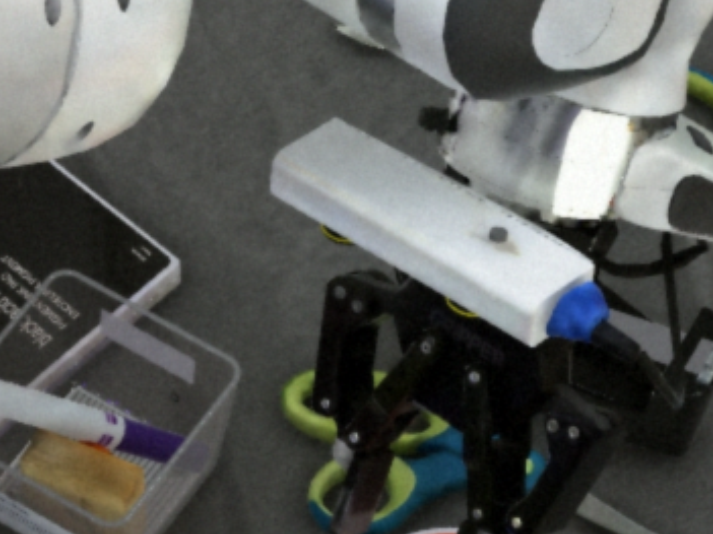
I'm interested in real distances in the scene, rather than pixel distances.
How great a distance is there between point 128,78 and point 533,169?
29.0 cm

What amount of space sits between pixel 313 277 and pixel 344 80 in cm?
11.5

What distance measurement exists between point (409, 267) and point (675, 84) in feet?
0.431

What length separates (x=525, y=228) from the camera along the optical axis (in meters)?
1.496

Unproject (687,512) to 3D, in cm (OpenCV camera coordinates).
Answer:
(14.8, 11.0, 178.3)

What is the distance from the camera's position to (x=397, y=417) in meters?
1.640

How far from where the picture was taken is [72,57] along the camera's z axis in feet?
4.096

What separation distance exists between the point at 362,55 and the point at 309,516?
26.0 centimetres

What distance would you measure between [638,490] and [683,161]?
286 millimetres

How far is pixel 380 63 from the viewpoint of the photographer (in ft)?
6.305

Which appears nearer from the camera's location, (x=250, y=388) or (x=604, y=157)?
(x=604, y=157)

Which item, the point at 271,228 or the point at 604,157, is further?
the point at 271,228

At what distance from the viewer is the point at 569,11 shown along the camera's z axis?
1.438m

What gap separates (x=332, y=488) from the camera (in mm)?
1788

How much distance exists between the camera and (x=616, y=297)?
179.4 cm

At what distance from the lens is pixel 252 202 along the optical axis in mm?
1876

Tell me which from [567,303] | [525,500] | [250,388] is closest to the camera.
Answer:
[567,303]

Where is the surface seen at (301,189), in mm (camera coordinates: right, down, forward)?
(-21, -29, 1517)

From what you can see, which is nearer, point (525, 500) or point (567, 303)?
point (567, 303)

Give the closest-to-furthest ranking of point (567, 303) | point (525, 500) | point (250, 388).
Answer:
point (567, 303) < point (525, 500) < point (250, 388)

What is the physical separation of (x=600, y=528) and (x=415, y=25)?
406mm

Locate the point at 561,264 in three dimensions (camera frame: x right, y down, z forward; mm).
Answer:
(76, -1, 1479)

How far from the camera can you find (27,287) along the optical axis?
71.91 inches
